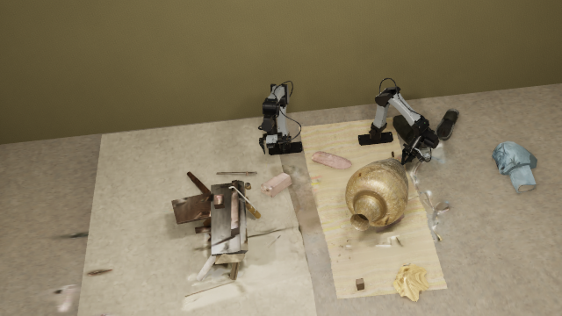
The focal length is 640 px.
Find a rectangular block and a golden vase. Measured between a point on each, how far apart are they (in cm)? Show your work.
Rectangular block: at (278, 186), depth ~ 352.8 cm
Golden vase: at (374, 183), depth ~ 313.1 cm
Gap across the image ~ 47.3 cm
Depth gap = 352.8 - 313.1 = 39.7 cm
Total distance = sqrt(gap across the image**2 + depth gap**2) = sqrt(47.3**2 + 39.7**2) = 61.8 cm
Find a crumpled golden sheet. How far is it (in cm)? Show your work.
Pixel: (409, 288)
Edge pixels: (396, 275), (428, 288)
Apparent span = sqrt((428 - 396)**2 + (288 - 275)**2) = 35 px
Actual span ~ 16.5 cm
Depth = focal length * actual span / apparent span = 640 * 16.5 / 35 = 301.7 cm
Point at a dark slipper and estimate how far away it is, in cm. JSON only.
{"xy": [447, 129], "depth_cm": 371.0}
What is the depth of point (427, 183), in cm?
349.8
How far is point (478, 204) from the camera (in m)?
3.376
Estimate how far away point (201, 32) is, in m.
3.446
